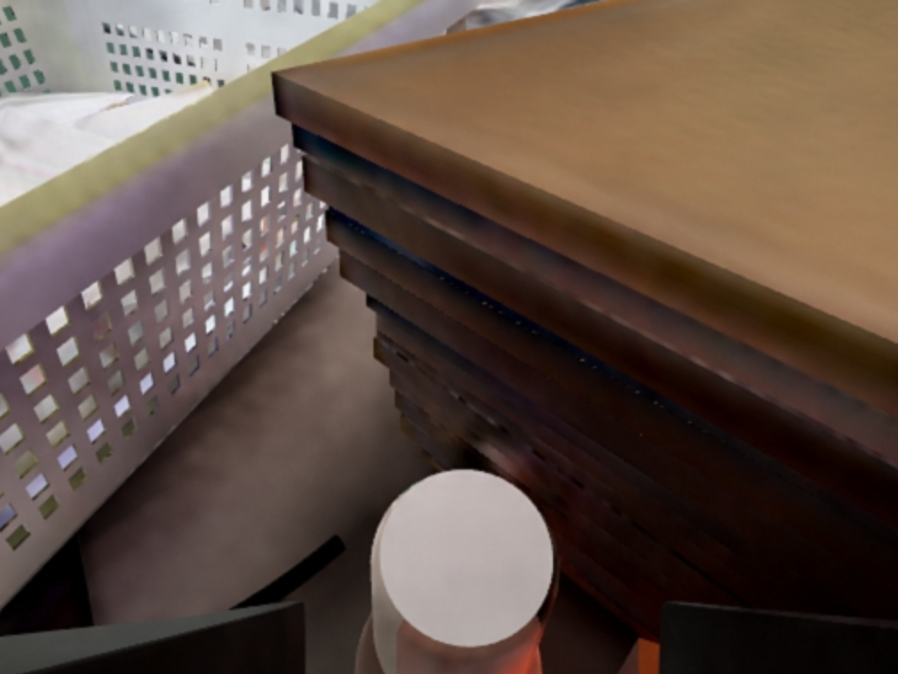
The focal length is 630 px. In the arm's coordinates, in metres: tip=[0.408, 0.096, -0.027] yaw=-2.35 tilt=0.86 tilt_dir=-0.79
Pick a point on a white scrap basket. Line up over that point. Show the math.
White scrap basket: pixel (89, 219)
Spot straight below the gripper: below the image
Error right in the image ≈ -0.070 m
Error up in the image ≈ 0.063 m
Image right, in the arm's axes = (cos(yaw), sin(yaw)) = (cos(-2.35), sin(-2.35)) = (-0.703, -0.711)
Image up, in the arm's axes = (-sin(yaw), cos(yaw)) = (0.711, -0.703)
Move = error right × image right + error up × image up = -0.070 × (-0.703, -0.711) + 0.063 × (0.711, -0.703) = (0.094, 0.005) m
New position = tip + move = (0.408, 0.096) + (0.094, 0.005) = (0.502, 0.101) m
Distance to move = √(0.094² + 0.005²) = 0.094 m
Lined up before moving (within 0.02 m)? 0.094 ≥ 0.02, so no
